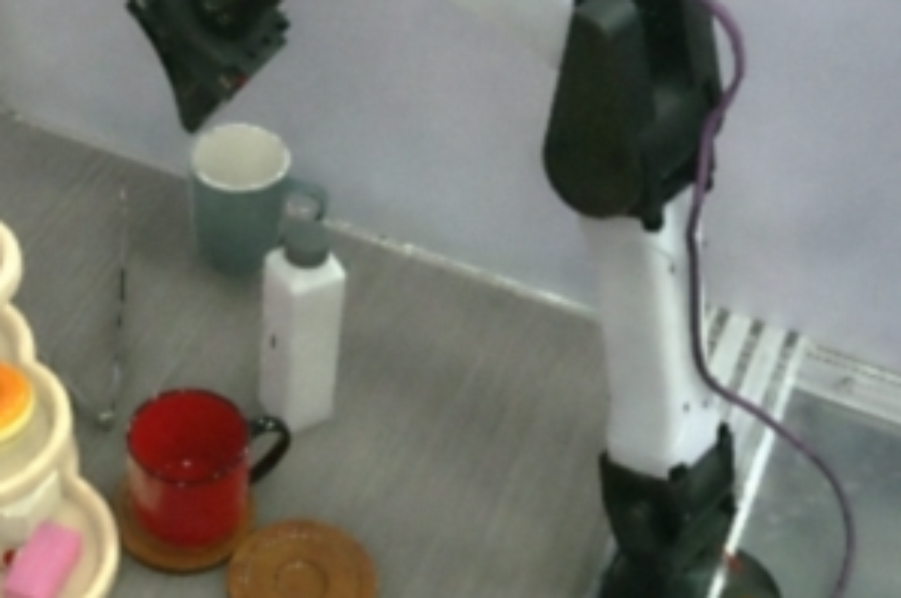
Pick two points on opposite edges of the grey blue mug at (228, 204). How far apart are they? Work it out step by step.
Real size ≈ 10.4 cm
Endpoints: (193, 232), (290, 155)
Apparent size = √((290 − 193)² + (232 − 155)²) = 124 px
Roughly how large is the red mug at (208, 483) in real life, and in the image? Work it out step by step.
Real size ≈ 11.5 cm
Endpoints: (208, 389), (208, 545)
Apparent size = 545 − 389 = 156 px
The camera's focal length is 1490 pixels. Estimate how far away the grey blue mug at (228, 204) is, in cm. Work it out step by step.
Distance from the camera = focal length × real size ÷ apparent size = 1490 × 10.4 ÷ 124 = 125.0 cm
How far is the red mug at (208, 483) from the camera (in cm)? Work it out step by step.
Distance from the camera = focal length × real size ÷ apparent size = 1490 × 11.5 ÷ 156 = 109.8 cm
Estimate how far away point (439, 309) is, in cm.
128.3
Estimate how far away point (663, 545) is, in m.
1.001
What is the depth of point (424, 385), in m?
1.231
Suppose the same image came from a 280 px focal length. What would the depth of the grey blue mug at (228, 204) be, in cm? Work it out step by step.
Distance from the camera = focal length × real size ÷ apparent size = 280 × 10.4 ÷ 124 = 23.5 cm
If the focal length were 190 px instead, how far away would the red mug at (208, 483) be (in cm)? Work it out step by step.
Distance from the camera = focal length × real size ÷ apparent size = 190 × 11.5 ÷ 156 = 14.0 cm
